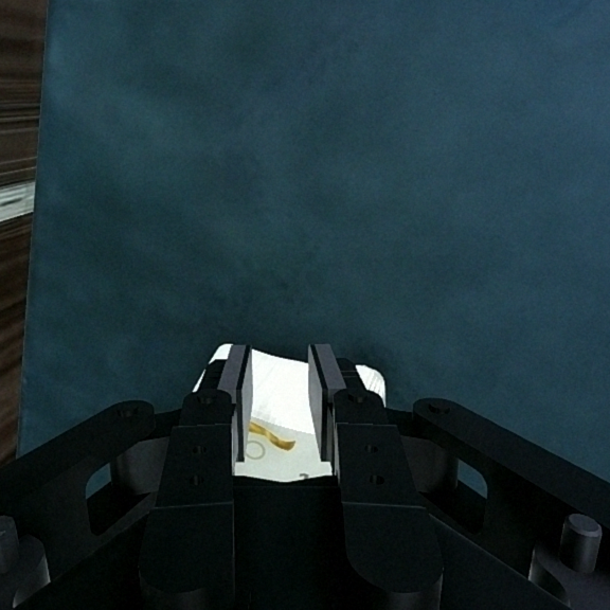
| claw tip to the spot at pixel x=262, y=357 distance (centimetres) | 8.3 |
| the spot at pixel x=291, y=409 L-R distance from jaws (centimetres; positive means right) | 0.6 |
| approach-axis distance from the gripper tips to the spot at pixel x=291, y=409 (centimetres) | 4.3 |
| the spot at pixel x=309, y=441 offset from fingertips along pointing direction (centimetres) | 3.1 |
| Cam-frame end effector up/down to face the spot at pixel x=291, y=409 | down |
